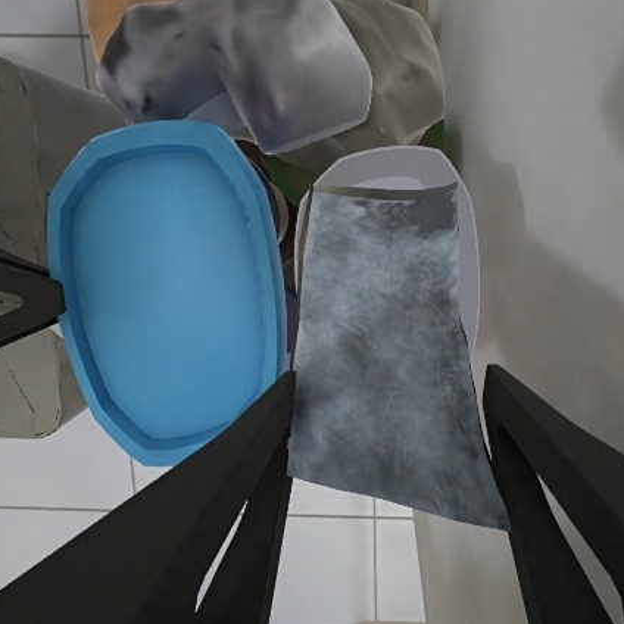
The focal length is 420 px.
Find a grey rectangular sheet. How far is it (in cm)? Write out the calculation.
Position in the image: (403, 330)
Edge pixels: (396, 190), (399, 504)
Span in pixels = sqrt((399 - 396)**2 + (504 - 190)**2) = 314 px
True span ~ 9.7 cm
Distance = focal length * true span / span in pixels = 420 * 9.7 / 314 = 13.0 cm
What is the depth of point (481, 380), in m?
0.265
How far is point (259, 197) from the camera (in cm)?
17.7
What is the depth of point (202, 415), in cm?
19.9
